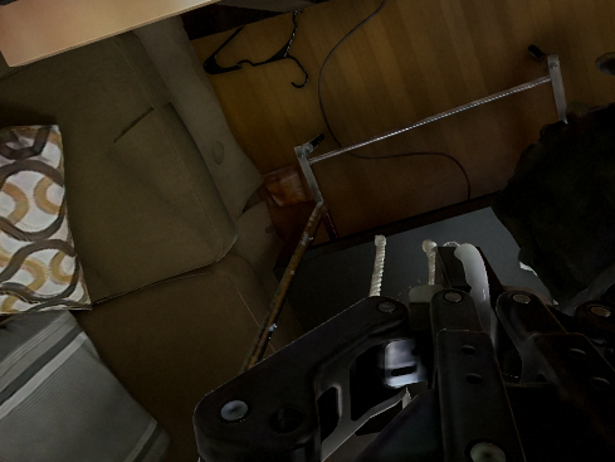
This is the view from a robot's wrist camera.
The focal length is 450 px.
Between the clothes rack @ x=299, y=252 and the orange-brown packet @ x=286, y=190, the nearer to the camera turns out to be the clothes rack.
Point x=99, y=97 lies at roughly 1002 mm from the camera.
The additional distance from the camera to point x=430, y=1, beyond point x=537, y=379, is 1074 mm.
The range from the camera to the striped grey pillow @ x=48, y=421 is 1209 mm.
As the crow flies, point x=430, y=1 to the orange-brown packet @ x=286, y=190 is 686 mm.
The camera sees point x=361, y=326 at a depth of 109 mm.
